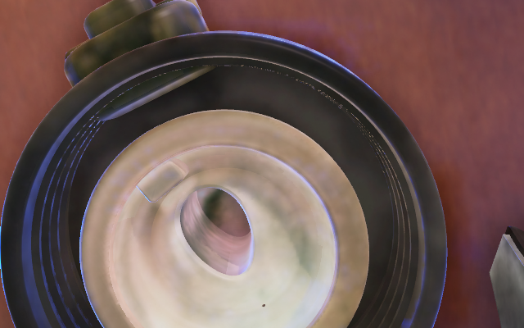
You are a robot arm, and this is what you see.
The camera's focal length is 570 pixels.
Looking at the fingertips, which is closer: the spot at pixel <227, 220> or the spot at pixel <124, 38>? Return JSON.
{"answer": "spot at pixel <227, 220>"}

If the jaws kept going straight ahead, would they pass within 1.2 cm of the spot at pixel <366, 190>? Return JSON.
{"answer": false}

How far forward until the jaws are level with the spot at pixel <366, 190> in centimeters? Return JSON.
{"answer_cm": 0.8}

